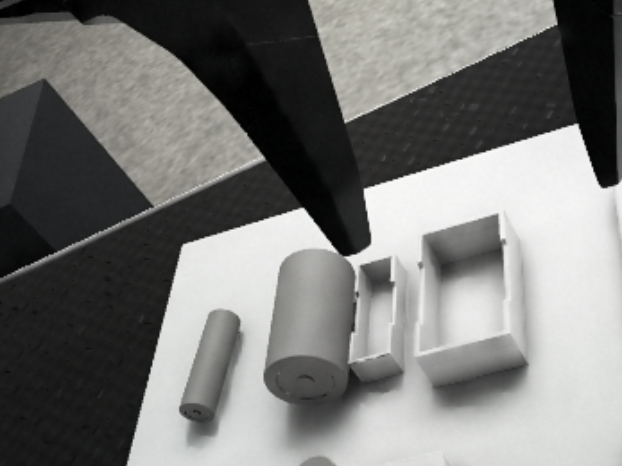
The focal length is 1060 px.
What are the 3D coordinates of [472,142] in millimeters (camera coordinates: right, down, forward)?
(78, -44, 508)

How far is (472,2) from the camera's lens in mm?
2075

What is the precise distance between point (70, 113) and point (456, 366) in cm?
48.9

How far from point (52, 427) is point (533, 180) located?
0.25 meters

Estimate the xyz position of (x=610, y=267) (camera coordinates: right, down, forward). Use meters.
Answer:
(0.118, 0.014, 0.407)

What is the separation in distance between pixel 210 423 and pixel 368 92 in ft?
5.33

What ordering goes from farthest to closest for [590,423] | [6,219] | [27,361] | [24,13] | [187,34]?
[6,219]
[27,361]
[590,423]
[24,13]
[187,34]

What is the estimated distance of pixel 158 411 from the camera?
47.9 cm

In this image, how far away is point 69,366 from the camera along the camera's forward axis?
0.54 m

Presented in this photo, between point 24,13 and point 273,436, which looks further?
point 273,436

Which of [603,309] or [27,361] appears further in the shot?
[27,361]

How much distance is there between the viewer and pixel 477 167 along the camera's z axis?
1.592ft

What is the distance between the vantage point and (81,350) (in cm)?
54.6

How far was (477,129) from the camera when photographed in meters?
0.51

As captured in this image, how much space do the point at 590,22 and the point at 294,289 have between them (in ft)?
0.84

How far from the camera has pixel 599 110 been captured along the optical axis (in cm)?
20.2

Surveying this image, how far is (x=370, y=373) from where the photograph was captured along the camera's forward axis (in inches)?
16.79
